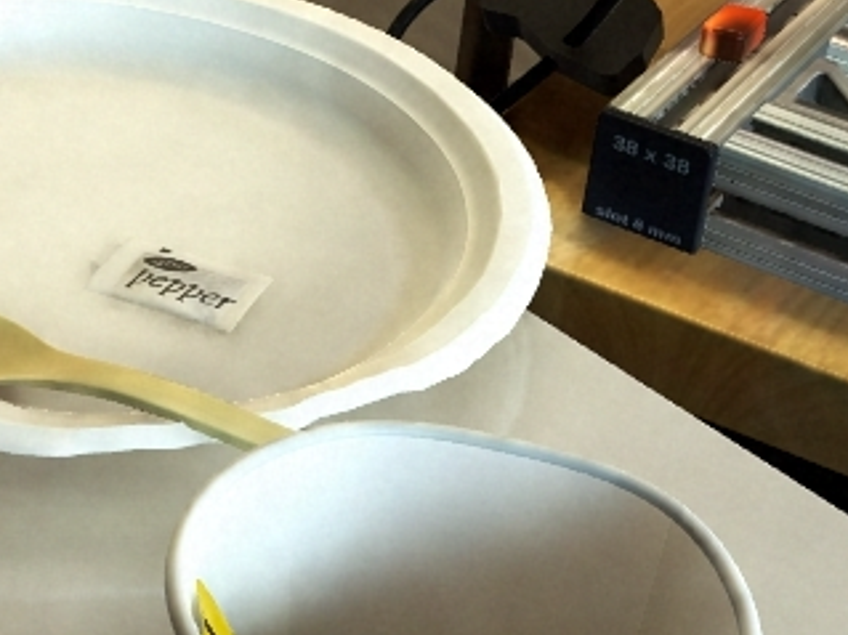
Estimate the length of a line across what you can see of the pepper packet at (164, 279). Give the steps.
Actual size ≈ 3.8 cm
Edges: (103, 262), (251, 305)
Apparent size = √((251 - 103)² + (305 - 262)²) = 154 px
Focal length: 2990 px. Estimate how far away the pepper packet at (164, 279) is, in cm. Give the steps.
Distance from the camera = focal length × actual size / apparent size = 2990 × 3.8 / 154 = 73.8 cm
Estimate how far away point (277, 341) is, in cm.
69.4
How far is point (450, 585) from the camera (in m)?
0.484
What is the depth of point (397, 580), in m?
0.485
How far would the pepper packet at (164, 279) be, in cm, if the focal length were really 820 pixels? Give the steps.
Distance from the camera = focal length × actual size / apparent size = 820 × 3.8 / 154 = 20.2 cm
